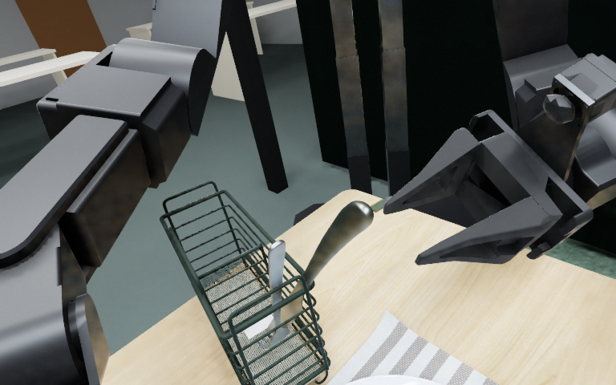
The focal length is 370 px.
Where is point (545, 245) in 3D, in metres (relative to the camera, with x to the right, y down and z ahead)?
(0.170, 0.038, 0.263)

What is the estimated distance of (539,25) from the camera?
1.733 ft

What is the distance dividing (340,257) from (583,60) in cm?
35.6

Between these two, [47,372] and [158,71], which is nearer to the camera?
[47,372]

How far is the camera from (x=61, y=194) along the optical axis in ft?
0.786

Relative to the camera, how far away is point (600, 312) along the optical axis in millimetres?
365

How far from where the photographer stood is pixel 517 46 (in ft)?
1.815

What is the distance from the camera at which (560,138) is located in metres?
0.228

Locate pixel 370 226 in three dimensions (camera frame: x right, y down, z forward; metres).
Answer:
(0.093, 0.050, 0.542)

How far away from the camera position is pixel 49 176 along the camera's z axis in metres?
0.250

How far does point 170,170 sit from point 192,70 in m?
0.110

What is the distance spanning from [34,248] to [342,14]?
663 millimetres

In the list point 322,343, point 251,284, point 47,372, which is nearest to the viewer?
point 47,372

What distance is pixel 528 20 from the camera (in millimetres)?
527

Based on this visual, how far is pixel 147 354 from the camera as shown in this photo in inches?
16.37

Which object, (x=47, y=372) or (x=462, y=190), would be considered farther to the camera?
(x=462, y=190)

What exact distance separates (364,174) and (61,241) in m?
0.725
